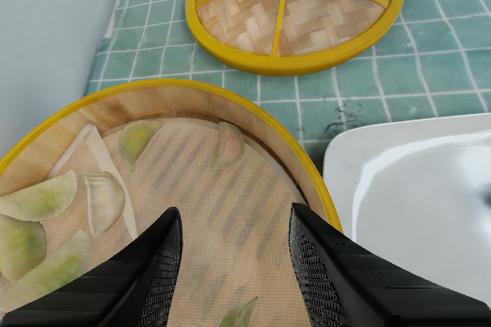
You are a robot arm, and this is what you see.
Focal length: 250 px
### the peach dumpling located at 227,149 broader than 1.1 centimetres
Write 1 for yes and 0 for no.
1

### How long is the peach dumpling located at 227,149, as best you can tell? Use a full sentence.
At its longest, the peach dumpling located at 227,149 measures roughly 3.8 centimetres.

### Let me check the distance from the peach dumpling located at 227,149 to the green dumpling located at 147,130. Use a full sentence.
In the real scene, the peach dumpling located at 227,149 and the green dumpling located at 147,130 are separated by 7.7 centimetres, point to point.

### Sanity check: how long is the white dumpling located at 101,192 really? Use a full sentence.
The maximum extent of the white dumpling located at 101,192 is roughly 4.6 centimetres.

